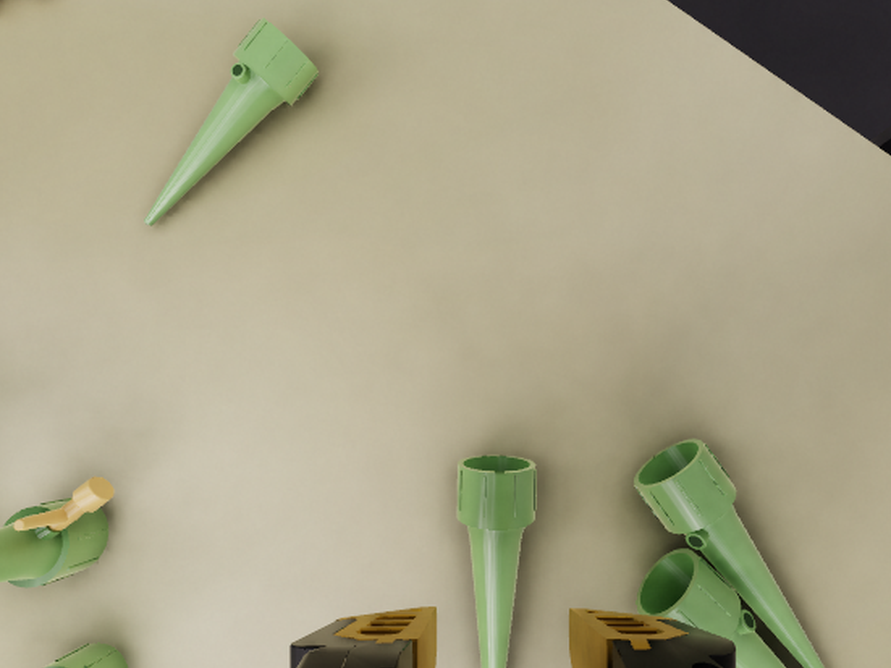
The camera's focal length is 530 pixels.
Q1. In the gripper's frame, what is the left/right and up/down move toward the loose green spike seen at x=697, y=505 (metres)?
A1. right: 0.068 metres; up: 0.037 metres

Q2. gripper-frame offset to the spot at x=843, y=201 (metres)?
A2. right: 0.148 metres; up: 0.154 metres; forward: 0.054 metres

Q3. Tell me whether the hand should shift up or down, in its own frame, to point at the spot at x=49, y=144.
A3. up

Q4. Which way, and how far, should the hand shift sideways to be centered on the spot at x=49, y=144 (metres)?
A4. left: 0.214 metres

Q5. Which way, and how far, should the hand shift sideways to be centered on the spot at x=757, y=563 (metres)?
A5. right: 0.092 metres

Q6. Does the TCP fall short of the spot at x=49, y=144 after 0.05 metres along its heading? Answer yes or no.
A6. yes

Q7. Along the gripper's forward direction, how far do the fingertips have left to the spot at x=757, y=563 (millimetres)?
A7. 20 millimetres

